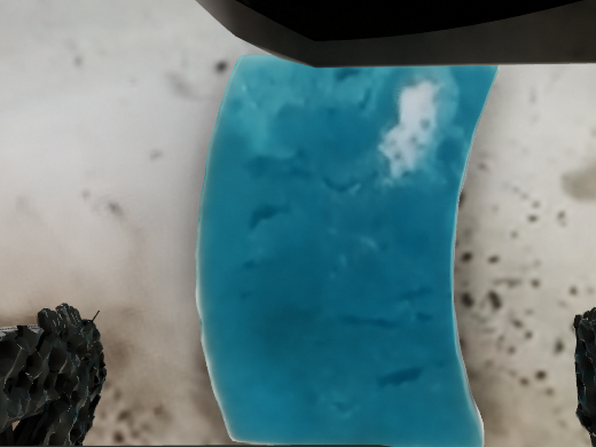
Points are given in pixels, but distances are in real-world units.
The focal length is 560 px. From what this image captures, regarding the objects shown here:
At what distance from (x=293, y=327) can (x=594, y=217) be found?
10.4cm

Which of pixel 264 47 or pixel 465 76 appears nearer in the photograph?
pixel 264 47

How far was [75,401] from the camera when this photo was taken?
0.326ft

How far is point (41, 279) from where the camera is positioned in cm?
17.9

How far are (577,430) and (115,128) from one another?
0.176 meters

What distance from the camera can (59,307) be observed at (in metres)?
0.096

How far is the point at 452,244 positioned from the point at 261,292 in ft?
0.179

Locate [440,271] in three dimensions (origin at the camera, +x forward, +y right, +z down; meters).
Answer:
(0.151, 0.039, 0.013)

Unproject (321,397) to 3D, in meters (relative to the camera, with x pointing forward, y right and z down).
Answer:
(0.161, 0.007, 0.050)

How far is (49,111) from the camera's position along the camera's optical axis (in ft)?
0.571

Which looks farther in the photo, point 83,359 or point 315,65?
point 83,359

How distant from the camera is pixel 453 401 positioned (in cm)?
15.7

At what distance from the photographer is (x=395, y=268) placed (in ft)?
0.499

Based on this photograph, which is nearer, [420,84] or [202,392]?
[420,84]

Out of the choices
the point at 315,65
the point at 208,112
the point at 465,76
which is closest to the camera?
the point at 315,65

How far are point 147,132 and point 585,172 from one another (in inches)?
5.57

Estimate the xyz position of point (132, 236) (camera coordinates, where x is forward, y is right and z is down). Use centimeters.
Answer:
(18.1, -5.3, 0.4)

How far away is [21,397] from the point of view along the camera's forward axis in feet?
0.265

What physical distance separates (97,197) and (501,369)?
14.2 centimetres

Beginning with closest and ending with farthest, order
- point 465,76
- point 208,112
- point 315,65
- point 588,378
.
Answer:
1. point 315,65
2. point 588,378
3. point 465,76
4. point 208,112

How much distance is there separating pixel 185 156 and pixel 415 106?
75 mm

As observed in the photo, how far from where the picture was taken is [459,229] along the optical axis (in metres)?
0.181

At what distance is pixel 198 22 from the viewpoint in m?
0.167
